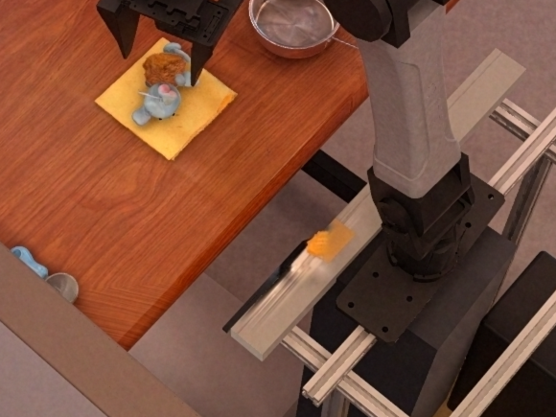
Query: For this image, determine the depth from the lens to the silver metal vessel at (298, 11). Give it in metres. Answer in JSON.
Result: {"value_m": 1.45}
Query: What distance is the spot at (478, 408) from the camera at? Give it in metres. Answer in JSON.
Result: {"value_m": 1.25}
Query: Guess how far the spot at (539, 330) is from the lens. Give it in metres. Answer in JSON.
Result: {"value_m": 1.29}
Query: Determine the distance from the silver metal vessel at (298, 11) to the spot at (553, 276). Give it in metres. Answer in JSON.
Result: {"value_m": 0.41}
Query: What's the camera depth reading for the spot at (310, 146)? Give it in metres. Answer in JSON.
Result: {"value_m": 1.38}
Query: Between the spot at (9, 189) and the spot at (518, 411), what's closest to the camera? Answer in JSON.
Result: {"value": "spot at (9, 189)"}
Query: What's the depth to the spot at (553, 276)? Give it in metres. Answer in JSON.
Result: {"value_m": 1.52}
